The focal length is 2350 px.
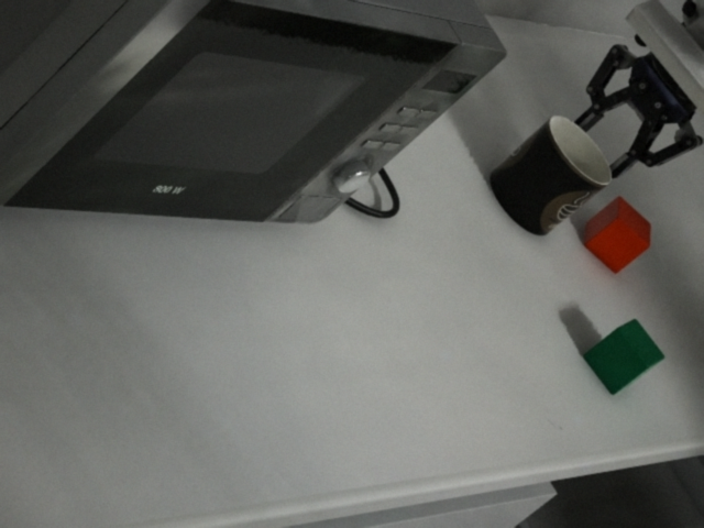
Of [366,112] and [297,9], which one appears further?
[366,112]

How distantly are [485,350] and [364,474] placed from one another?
1.051 ft

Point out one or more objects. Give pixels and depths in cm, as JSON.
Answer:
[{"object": "black cup", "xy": [538, 173], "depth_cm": 236.1}, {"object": "black power cable", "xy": [361, 207], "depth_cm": 214.8}]

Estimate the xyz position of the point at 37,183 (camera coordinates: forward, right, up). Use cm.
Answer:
(171.4, -22.9, 5.9)

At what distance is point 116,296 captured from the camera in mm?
1783

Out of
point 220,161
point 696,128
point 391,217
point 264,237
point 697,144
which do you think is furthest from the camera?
point 696,128

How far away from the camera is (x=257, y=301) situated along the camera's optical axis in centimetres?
192.7

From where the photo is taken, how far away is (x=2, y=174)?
1.676m

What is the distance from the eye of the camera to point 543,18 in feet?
9.149

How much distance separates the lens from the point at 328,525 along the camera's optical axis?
1.918m

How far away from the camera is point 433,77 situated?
190.3cm

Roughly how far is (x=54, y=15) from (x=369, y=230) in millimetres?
571

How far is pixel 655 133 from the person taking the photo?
2.402 meters

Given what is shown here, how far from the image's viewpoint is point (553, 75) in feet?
8.935

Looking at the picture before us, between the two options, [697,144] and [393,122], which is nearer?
[393,122]

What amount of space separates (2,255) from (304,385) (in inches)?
11.93

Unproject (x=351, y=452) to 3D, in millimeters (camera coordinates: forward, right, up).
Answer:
(1884, 0, -151)

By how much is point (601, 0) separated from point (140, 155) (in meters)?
1.194
